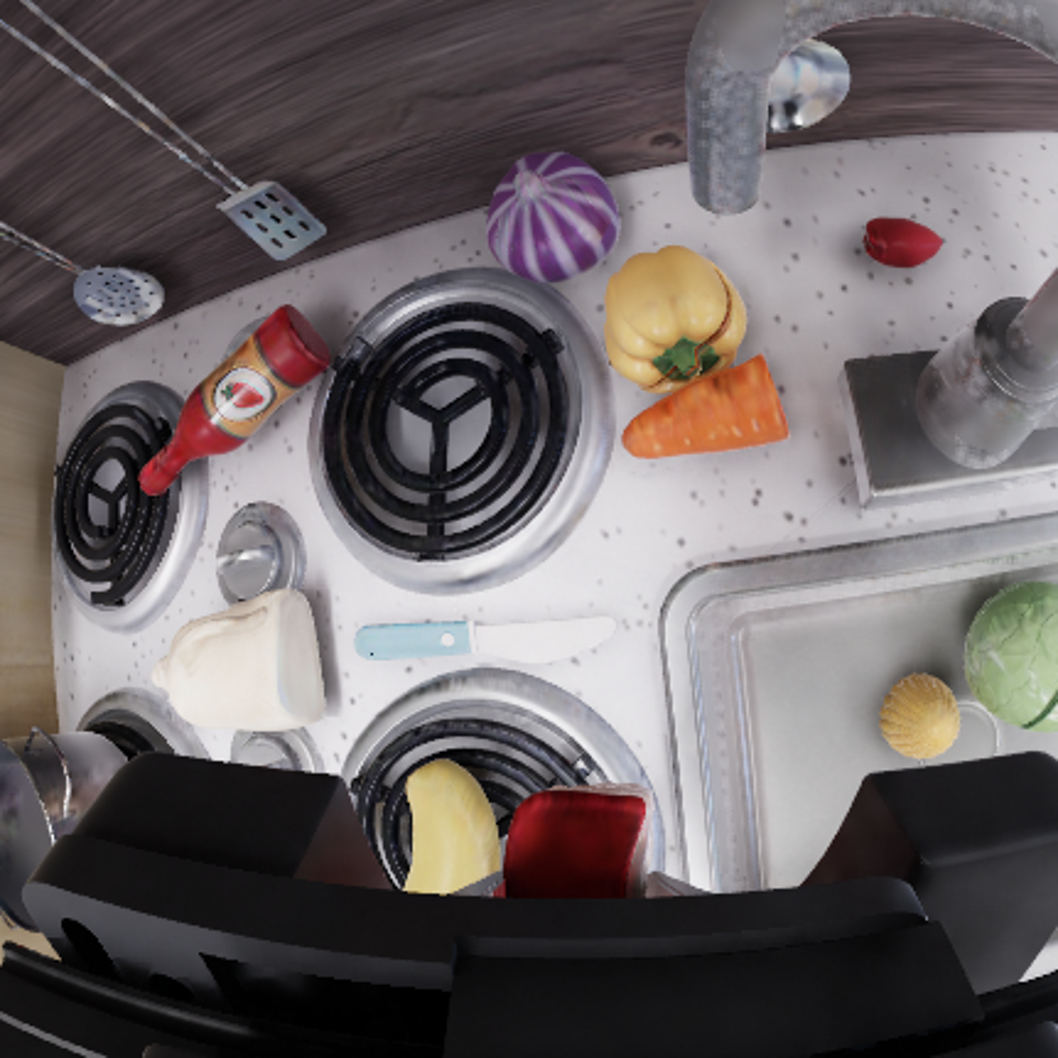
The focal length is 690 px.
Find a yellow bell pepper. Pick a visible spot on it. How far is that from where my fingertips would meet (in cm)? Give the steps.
Where the fingertips would meet: at (574, 886), depth ~ 14.3 cm
Yellow bell pepper: at (681, 312), depth ~ 21.2 cm
Ahead = object depth - fingertip depth = 21.2 - 14.3 = 6.9 cm
Right of the fingertips ~ 3.3 cm
Down from the fingertips ~ -15.0 cm
Distance = sqrt(ahead**2 + right**2 + down**2) = sqrt(6.9**2 + 3.3**2 + (-15.0)**2) = 16.8 cm
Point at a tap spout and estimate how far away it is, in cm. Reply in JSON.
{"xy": [737, 35], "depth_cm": 9.1}
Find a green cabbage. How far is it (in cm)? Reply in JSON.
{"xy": [1007, 646], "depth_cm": 22.9}
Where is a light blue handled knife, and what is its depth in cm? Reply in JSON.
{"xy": [460, 634], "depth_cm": 25.7}
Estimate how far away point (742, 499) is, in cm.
24.5
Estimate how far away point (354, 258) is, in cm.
30.1
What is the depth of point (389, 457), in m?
0.260
